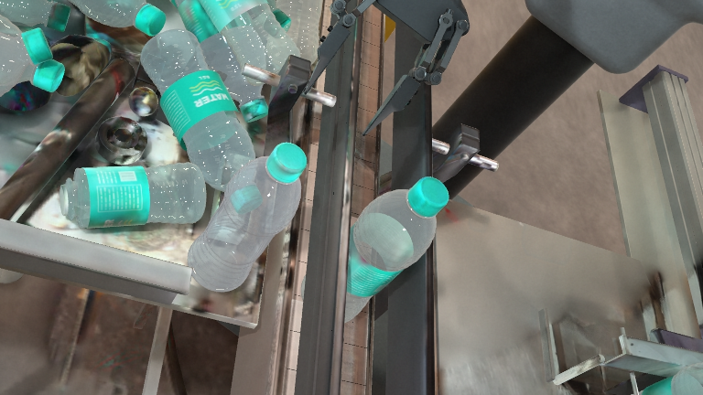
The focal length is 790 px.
Before I do anything, I need to know how wide the plastic bottle at pixel (125, 192) is. A rough figure will do. -> 6 cm
I want to know how far the plastic bottle at pixel (125, 192) is from the camera. A rough figure will do. -> 76 cm
Pick the farther one: the bottle at pixel (398, 240) or the brown pipe at pixel (60, 136). -> the brown pipe
